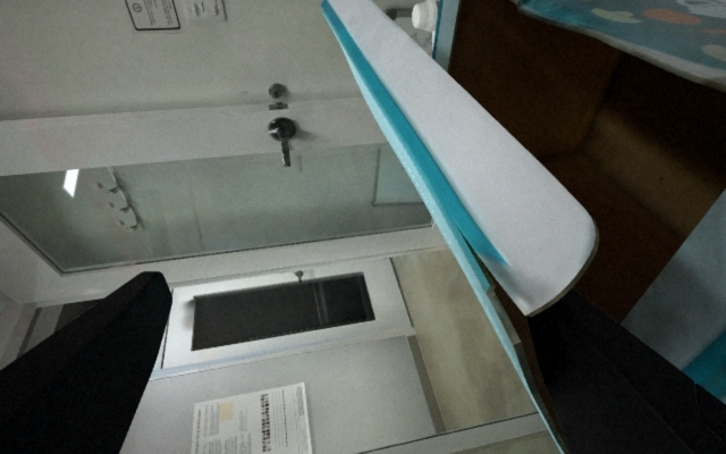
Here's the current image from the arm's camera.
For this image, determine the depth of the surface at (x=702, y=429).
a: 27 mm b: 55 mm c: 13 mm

b

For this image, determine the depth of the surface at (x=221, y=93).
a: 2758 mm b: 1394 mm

b

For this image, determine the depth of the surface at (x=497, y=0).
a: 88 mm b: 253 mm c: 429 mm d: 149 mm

b

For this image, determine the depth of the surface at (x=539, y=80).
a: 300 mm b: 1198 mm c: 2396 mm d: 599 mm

a

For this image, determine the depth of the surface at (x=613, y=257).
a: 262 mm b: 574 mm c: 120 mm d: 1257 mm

a

